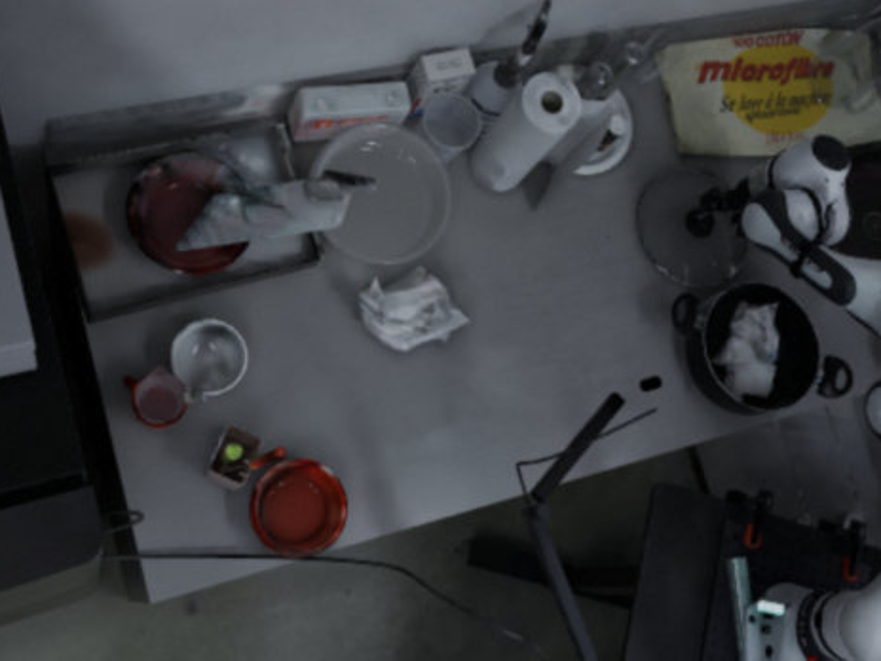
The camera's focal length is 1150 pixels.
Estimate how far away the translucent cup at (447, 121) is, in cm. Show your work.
Real span ≈ 11.2 cm
Edge pixels: (429, 101), (470, 145)
Apparent span = √((470 - 429)² + (145 - 101)²) = 60 px
Depth = focal length × real span / apparent span = 1150 × 11.2 / 60 = 214.7 cm
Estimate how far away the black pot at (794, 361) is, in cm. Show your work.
Real span ≈ 26.2 cm
Edge pixels: (685, 362), (816, 333)
Apparent span = √((816 - 685)² + (362 - 333)²) = 134 px
Depth = focal length × real span / apparent span = 1150 × 26.2 / 134 = 224.9 cm
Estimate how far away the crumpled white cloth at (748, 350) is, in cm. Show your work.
Real span ≈ 10.8 cm
Edge pixels: (721, 349), (776, 352)
Apparent span = √((776 - 721)² + (352 - 349)²) = 55 px
Depth = focal length × real span / apparent span = 1150 × 10.8 / 55 = 225.8 cm
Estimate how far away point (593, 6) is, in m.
2.08
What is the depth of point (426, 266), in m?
2.11
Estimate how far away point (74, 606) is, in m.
2.68
